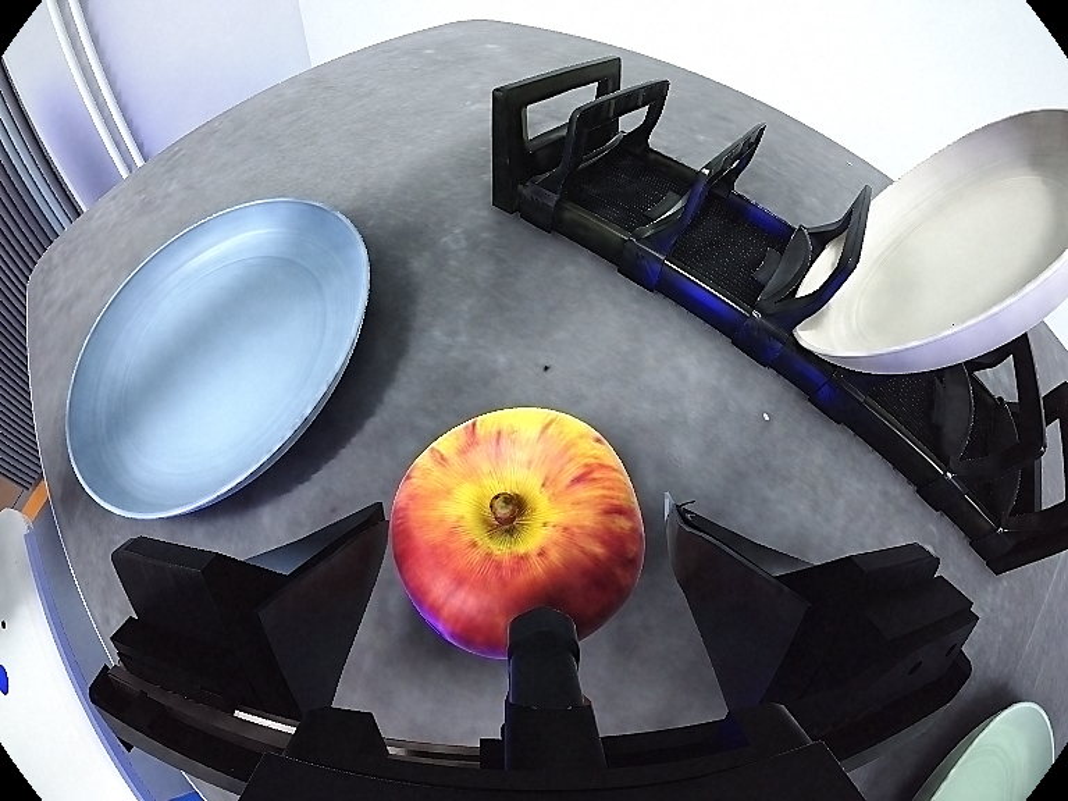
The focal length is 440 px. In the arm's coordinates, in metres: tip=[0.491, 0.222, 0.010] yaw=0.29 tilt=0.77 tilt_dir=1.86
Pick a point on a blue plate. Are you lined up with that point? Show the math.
Blue plate: at (234, 348)
Going straight down, the gripper lands at: (524, 535)
Error right in the image ≈ -0.150 m
Error up in the image ≈ 0.082 m
Image right, in the arm's axes = (cos(yaw), sin(yaw)) = (cos(0.29), sin(0.29)) = (0.958, 0.286)
Image up, in the arm's axes = (-sin(yaw), cos(yaw)) = (-0.286, 0.958)
Move = error right × image right + error up × image up = -0.150 × (0.958, 0.286) + 0.082 × (-0.286, 0.958) = (-0.167, 0.036) m
New position = tip + move = (0.491, 0.222) + (-0.167, 0.036) = (0.324, 0.258) m
Length of the move = √((-0.167)² + 0.036²) = 0.171 m
Lined up (within 0.02 m)? 0.171 ≥ 0.02, so no
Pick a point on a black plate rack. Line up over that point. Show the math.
Black plate rack: at (721, 266)
Going straight down, the gripper lands at: (524, 535)
Error right in the image ≈ 0.109 m
Error up in the image ≈ 0.141 m
Image right, in the arm's axes = (cos(yaw), sin(yaw)) = (cos(0.29), sin(0.29)) = (0.958, 0.286)
Image up, in the arm's axes = (-sin(yaw), cos(yaw)) = (-0.286, 0.958)
Move = error right × image right + error up × image up = 0.109 × (0.958, 0.286) + 0.141 × (-0.286, 0.958) = (0.064, 0.166) m
New position = tip + move = (0.491, 0.222) + (0.064, 0.166) = (0.555, 0.388) m
Length of the move = √(0.064² + 0.166²) = 0.178 m
Lined up before the move (within 0.02 m)? 0.178 ≥ 0.02, so no
